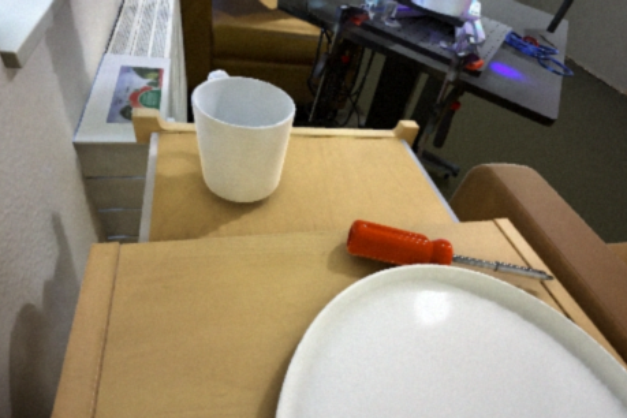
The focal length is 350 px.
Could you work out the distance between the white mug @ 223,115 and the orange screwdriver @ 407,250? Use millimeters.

235 mm

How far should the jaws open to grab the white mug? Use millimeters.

84 mm

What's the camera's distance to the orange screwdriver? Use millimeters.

290 mm

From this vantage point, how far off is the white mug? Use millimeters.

370 mm

